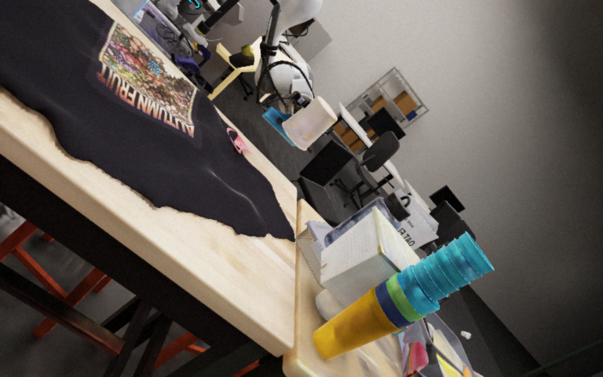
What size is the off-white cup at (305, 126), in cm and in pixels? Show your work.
Physical span ≈ 13.6 cm
Endpoints: (290, 139), (330, 106)
Apparent span = √((330 − 290)² + (139 − 106)²) = 52 px
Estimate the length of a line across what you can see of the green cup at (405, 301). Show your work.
Physical span ≈ 8.3 cm
Endpoints: (390, 278), (417, 320)
Apparent span = √((417 − 390)² + (320 − 278)²) = 50 px
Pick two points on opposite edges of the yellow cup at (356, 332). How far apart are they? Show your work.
Physical span ≈ 7.1 cm
Endpoints: (343, 311), (364, 345)
Apparent span = √((364 − 343)² + (345 − 311)²) = 40 px
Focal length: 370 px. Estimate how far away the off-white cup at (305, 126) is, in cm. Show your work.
Depth = focal length × physical span / apparent span = 370 × 13.6 / 52 = 96.8 cm
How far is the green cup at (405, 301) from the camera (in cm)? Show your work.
Depth = focal length × physical span / apparent span = 370 × 8.3 / 50 = 61.4 cm
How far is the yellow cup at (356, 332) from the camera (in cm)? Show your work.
Depth = focal length × physical span / apparent span = 370 × 7.1 / 40 = 65.7 cm
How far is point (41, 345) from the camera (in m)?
1.243
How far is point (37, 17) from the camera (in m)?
0.615
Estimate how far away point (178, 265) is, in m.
0.564
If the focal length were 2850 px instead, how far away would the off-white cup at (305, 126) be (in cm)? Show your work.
Depth = focal length × physical span / apparent span = 2850 × 13.6 / 52 = 745.4 cm
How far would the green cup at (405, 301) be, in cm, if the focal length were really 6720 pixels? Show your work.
Depth = focal length × physical span / apparent span = 6720 × 8.3 / 50 = 1115.5 cm
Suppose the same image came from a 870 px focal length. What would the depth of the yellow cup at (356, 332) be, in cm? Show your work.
Depth = focal length × physical span / apparent span = 870 × 7.1 / 40 = 154.4 cm
